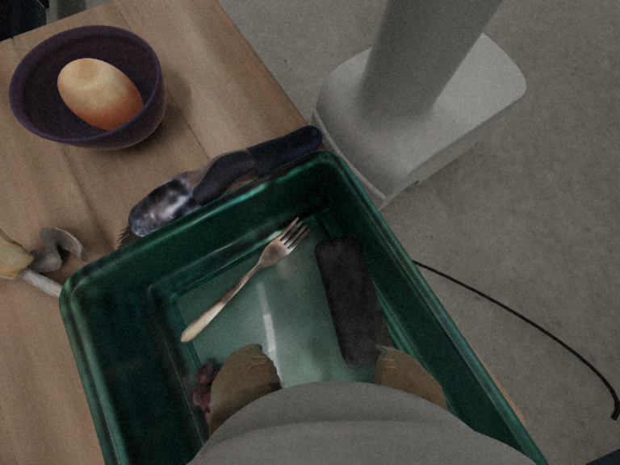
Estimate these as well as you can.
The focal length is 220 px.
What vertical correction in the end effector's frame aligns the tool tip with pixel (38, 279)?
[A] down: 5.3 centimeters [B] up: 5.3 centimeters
B

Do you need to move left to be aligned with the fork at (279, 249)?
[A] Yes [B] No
A

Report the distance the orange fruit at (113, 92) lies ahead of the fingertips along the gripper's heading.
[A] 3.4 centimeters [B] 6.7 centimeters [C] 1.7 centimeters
A

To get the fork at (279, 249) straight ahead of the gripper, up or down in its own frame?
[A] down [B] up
B

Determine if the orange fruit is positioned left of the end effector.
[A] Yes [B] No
A

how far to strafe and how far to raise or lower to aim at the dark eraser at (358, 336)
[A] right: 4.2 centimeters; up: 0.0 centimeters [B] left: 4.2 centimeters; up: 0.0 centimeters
A

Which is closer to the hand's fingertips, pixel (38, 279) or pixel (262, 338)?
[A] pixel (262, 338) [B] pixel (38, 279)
A

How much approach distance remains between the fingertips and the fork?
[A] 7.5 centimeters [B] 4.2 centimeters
A

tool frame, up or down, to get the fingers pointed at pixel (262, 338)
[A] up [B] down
B

